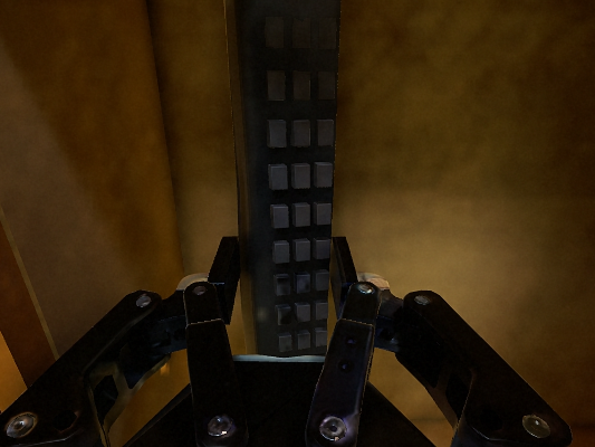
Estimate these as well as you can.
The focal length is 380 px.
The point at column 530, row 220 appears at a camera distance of 21.4 centimetres.
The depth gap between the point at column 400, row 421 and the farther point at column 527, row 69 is 8.3 centimetres.
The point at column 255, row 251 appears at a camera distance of 16.5 centimetres.
